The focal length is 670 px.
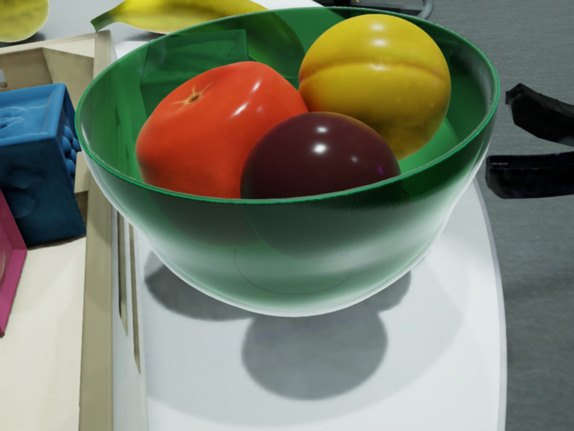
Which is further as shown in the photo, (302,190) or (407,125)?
(407,125)

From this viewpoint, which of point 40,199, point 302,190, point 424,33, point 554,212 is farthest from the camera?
point 554,212

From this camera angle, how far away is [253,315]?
0.274 m

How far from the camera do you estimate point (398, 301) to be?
273 mm

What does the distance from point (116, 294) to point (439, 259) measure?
0.142 meters

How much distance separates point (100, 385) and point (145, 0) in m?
0.382

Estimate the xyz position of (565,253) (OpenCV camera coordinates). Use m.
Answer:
(0.561, 0.076, 1.355)

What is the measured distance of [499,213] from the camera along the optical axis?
1.474m

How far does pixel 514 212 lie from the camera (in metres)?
1.471

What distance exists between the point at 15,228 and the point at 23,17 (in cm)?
26.9

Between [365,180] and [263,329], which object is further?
[263,329]

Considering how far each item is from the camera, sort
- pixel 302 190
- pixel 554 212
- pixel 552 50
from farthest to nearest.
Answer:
pixel 552 50, pixel 554 212, pixel 302 190

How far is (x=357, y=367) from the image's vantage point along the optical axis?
24.8 centimetres

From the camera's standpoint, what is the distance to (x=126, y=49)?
502mm

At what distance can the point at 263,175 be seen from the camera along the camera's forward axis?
8.13 inches

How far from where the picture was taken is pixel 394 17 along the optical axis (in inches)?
10.25

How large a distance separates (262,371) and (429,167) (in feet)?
0.339

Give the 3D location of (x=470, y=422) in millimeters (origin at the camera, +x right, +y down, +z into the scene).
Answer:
(62, 70, 226)

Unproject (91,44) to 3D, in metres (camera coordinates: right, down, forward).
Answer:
(-0.107, -0.093, 0.368)

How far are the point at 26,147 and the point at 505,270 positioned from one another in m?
1.185

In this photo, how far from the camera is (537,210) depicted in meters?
1.470

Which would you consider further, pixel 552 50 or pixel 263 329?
pixel 552 50

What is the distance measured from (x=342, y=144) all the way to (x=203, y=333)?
0.106 meters
